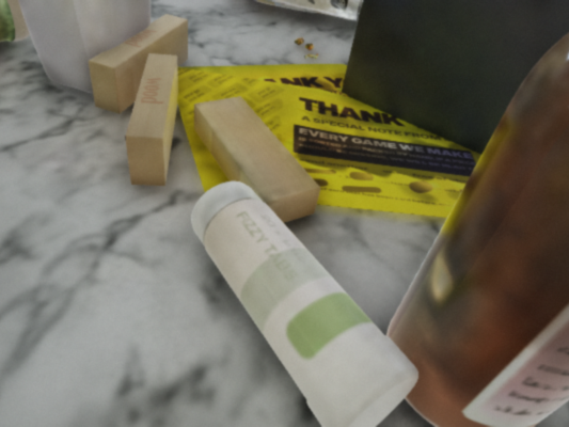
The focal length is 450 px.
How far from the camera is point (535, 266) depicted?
0.286 feet

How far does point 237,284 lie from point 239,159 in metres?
0.066

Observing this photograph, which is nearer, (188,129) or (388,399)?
(388,399)

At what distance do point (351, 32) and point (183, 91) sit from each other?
0.170 metres

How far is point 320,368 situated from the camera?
0.367 ft

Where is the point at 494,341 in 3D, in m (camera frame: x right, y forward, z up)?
(0.047, 0.102, -0.028)

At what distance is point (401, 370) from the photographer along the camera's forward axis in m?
0.109

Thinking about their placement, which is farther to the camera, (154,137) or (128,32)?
(128,32)

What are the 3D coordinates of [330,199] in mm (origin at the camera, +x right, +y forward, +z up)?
(20, 200, 6)

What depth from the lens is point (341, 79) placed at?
28.1cm

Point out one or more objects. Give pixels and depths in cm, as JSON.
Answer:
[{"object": "small white tube", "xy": [314, 315], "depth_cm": 11.9}, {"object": "wooden block", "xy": [251, 165], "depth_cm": 18.4}, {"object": "yellow leaflet", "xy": [310, 77], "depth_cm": 27.5}]

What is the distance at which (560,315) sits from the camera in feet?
0.293

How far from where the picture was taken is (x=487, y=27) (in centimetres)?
21.0

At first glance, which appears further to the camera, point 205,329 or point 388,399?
point 205,329

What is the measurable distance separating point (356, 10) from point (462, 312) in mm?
313

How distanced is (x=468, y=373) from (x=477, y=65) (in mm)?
163

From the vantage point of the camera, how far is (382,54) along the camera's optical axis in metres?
0.245

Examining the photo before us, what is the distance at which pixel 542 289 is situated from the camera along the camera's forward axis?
8.8 cm
